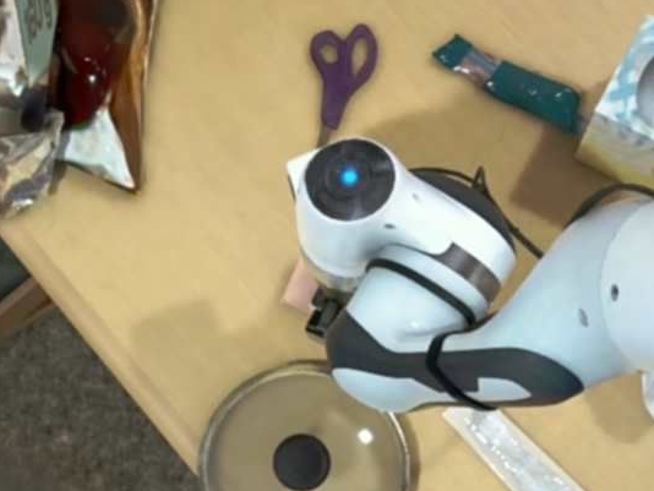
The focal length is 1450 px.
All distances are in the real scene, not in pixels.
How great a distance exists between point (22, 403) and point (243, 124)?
48.9cm

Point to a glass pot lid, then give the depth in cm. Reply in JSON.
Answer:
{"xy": [279, 476], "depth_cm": 133.7}

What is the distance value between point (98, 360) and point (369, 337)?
74.5 centimetres

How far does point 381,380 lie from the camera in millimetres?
1089

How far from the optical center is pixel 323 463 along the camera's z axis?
134.0 centimetres

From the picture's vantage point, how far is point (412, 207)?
1.10m

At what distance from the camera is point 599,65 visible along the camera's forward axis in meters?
1.53

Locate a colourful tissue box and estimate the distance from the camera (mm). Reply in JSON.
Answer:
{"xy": [644, 126], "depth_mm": 1377}

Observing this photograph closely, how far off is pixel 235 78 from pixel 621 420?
52.7 centimetres

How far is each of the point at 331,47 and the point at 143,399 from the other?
1.382 ft

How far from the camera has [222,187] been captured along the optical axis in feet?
4.93

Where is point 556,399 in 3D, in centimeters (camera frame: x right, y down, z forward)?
(15.3, 10.4, 98.0)

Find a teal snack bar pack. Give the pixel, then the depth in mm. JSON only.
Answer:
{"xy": [496, 71], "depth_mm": 1520}

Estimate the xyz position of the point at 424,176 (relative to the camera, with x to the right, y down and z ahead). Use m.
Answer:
(0.076, -0.053, 1.150)

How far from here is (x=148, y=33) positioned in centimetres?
152.8

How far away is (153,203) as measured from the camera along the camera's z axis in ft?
4.92

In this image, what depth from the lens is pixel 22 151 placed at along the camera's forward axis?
1.43 m
